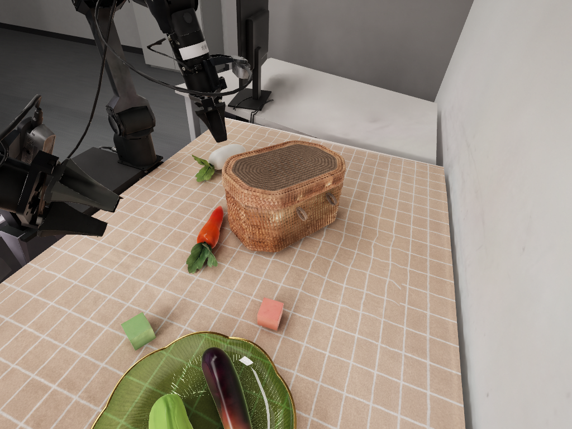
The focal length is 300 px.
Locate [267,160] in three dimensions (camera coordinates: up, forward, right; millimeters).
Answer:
(114, 633, -39)

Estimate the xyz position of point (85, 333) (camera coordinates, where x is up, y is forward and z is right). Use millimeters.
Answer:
(-191, 483, -323)

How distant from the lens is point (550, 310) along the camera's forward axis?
35.4cm

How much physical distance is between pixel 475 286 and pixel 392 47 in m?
1.507

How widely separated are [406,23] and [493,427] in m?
1.741

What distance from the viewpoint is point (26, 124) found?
14.44 inches

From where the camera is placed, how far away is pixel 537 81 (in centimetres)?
55.1

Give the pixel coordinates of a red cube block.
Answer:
(271, 311)

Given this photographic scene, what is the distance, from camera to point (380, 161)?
96.4 centimetres

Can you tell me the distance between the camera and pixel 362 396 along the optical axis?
440mm

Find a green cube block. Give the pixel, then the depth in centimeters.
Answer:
(136,326), 46.2 centimeters

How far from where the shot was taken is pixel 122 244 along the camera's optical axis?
2.060 ft

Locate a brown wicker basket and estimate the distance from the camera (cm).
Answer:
[272, 192], 54.0 cm

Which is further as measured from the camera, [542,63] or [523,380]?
[542,63]

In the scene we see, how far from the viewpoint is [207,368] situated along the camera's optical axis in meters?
0.414

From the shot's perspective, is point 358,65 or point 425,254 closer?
point 425,254

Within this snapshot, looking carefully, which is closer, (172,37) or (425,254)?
(172,37)

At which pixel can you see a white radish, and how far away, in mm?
(216, 163), 827 mm

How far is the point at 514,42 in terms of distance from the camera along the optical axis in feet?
2.383

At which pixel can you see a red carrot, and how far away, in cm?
(202, 246), 61.1 cm

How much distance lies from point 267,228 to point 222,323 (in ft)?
0.621

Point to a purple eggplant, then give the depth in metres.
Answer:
[225,391], 0.391 metres

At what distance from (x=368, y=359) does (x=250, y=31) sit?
111.1 cm
